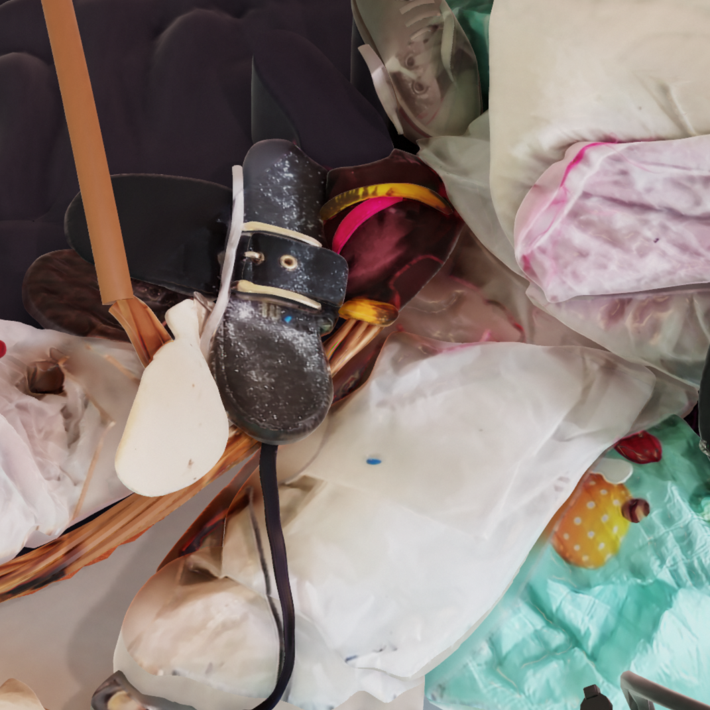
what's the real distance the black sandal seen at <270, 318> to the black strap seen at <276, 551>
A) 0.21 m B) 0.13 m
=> B)
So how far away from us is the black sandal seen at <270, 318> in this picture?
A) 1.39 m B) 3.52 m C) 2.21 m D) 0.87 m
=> A)
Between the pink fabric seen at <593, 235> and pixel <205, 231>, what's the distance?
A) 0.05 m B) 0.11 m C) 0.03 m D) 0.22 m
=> D)
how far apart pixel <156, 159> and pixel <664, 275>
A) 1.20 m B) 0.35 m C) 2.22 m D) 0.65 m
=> B)
